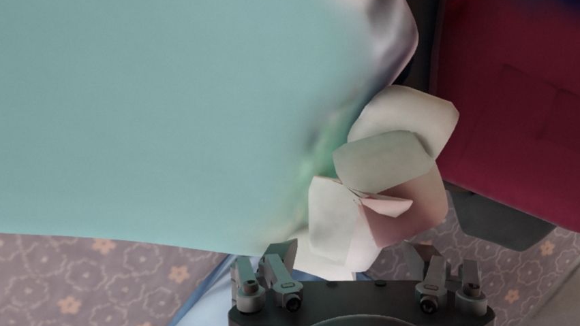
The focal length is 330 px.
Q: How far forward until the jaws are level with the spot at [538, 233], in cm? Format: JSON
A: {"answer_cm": 21.6}
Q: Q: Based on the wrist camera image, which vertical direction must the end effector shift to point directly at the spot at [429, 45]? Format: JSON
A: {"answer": "up"}
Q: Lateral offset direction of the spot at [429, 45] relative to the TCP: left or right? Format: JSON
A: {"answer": "right"}
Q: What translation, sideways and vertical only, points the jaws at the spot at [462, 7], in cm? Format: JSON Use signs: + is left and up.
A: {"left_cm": -11.9, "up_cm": 20.5}
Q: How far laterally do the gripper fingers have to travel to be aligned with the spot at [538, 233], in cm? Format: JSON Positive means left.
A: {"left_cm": -25.9}
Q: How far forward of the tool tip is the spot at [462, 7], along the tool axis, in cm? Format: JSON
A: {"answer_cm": 13.6}
